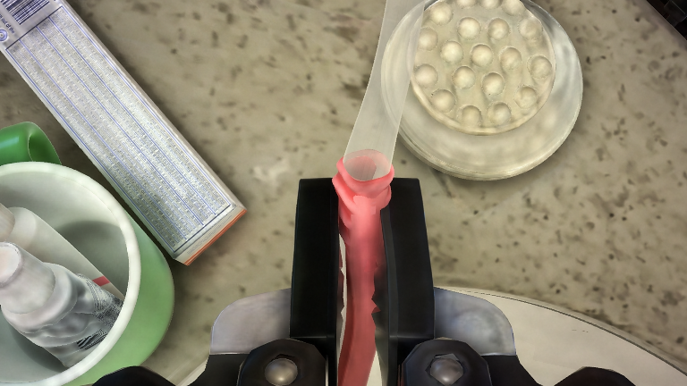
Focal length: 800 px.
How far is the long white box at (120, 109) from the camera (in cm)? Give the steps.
Actual size ≈ 3.7 cm
Opposite edges: (78, 146), (143, 90)
Apparent size = √((143 - 78)² + (146 - 90)²) = 86 px
Depth = focal length · actual size / apparent size = 800 · 3.7 / 86 = 34.4 cm
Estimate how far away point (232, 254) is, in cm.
35.2
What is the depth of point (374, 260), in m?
0.140
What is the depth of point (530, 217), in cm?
35.9
